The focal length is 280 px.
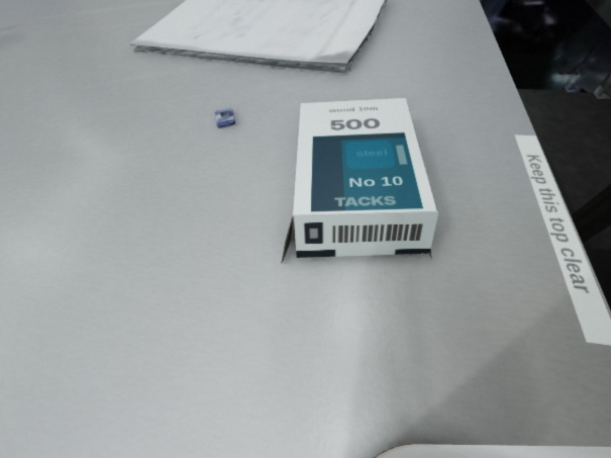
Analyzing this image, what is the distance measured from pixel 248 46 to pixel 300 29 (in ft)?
0.17

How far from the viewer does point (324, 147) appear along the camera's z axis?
14.6 cm

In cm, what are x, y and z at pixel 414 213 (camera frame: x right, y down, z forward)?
(4.7, -0.6, 12.0)

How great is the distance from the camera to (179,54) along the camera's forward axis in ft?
0.85

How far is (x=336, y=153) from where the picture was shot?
14.3cm

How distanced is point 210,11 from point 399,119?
0.27 m

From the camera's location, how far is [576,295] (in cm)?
11.8

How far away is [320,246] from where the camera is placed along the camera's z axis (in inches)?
5.09

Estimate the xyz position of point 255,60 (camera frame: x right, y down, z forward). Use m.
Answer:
(-0.043, -0.144, 0.240)

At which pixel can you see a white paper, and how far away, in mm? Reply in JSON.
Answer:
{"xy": [270, 38], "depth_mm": 253}

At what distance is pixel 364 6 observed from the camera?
10.71 inches

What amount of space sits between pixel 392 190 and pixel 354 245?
3.0 centimetres

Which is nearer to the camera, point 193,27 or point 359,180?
point 359,180

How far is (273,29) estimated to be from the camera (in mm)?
263

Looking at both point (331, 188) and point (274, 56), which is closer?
point (331, 188)

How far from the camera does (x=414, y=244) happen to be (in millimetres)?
127

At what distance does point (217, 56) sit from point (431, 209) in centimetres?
23.5

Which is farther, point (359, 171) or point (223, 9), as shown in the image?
point (223, 9)
